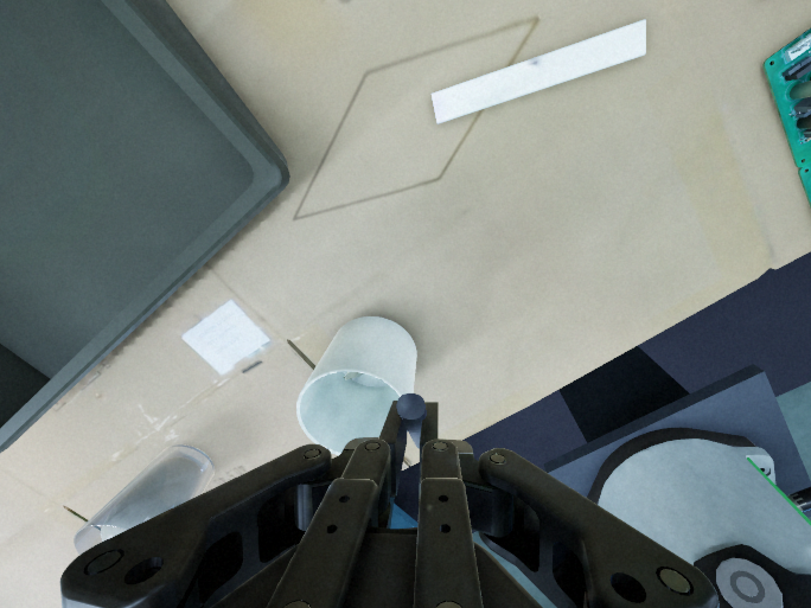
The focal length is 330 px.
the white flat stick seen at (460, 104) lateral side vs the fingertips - Right.
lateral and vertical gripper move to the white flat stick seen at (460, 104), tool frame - Right 2.5 centimetres, then up 18.8 centimetres.
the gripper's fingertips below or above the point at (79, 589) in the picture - Above.
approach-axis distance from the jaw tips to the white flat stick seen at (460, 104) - 10.4 centimetres.
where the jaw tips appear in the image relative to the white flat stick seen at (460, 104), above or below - Below.
